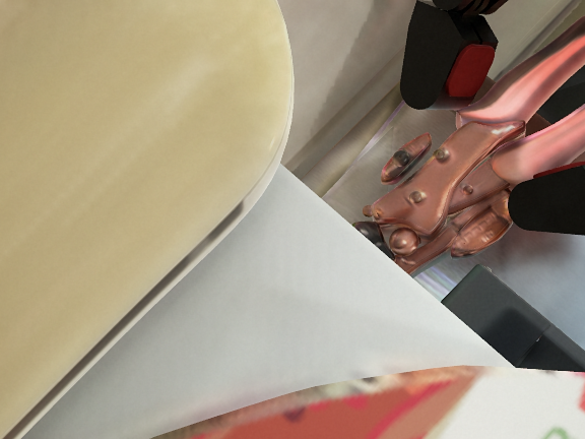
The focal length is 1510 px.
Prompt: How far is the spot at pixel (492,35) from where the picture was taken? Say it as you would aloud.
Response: eighty-one centimetres

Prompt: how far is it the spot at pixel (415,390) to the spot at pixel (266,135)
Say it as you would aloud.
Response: eleven centimetres

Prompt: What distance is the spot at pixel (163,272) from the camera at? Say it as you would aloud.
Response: fifty centimetres

